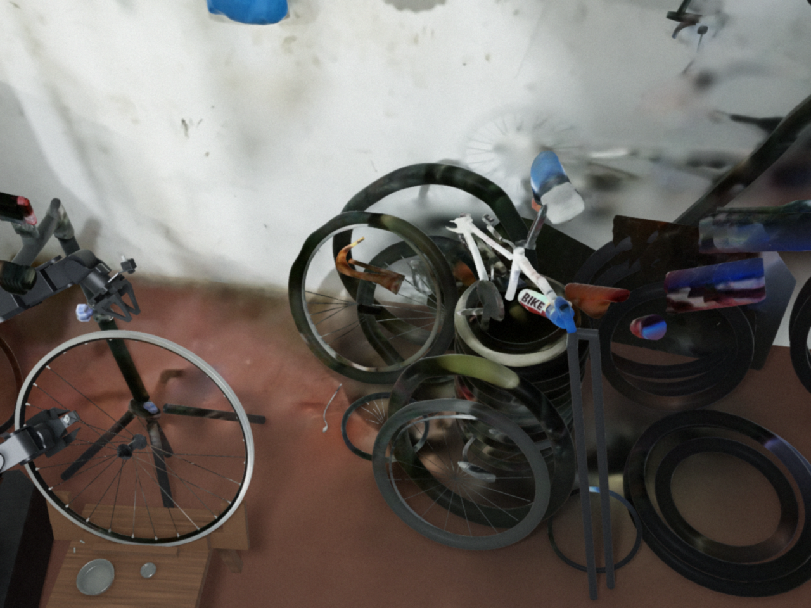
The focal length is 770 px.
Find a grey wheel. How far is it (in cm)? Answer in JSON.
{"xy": [460, 540], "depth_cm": 245.0}
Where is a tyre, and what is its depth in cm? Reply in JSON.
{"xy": [672, 544], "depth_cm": 235.6}
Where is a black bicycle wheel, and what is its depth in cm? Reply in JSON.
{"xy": [426, 244], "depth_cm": 267.2}
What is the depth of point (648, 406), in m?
2.789
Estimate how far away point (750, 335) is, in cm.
257.0
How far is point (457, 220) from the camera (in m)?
2.330
